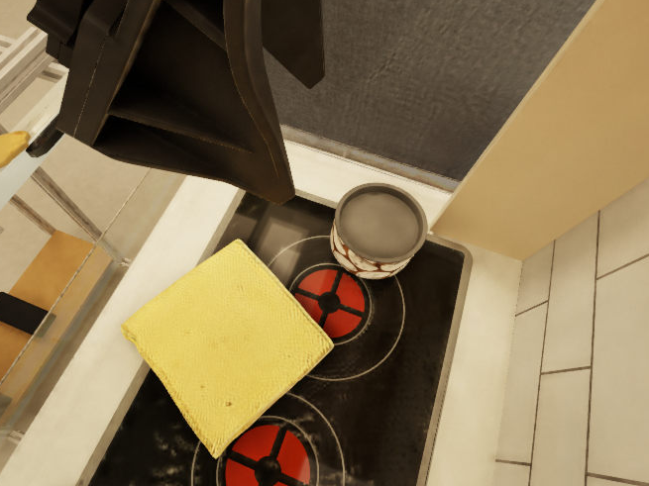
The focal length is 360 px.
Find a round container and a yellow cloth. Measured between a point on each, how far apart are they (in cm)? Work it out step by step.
Round container: at (380, 245), depth ≈ 24.8 cm
Yellow cloth: at (189, 338), depth ≈ 23.6 cm
Difference across the image ≈ 14.3 cm
Depth difference = 24.8 - 23.6 = 1.2 cm
Distance = √(difference across the image² + depth difference²) = √(14.3² + 1.2²) = 14.4 cm
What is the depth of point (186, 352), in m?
0.233
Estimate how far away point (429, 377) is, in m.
0.238
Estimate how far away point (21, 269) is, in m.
1.000
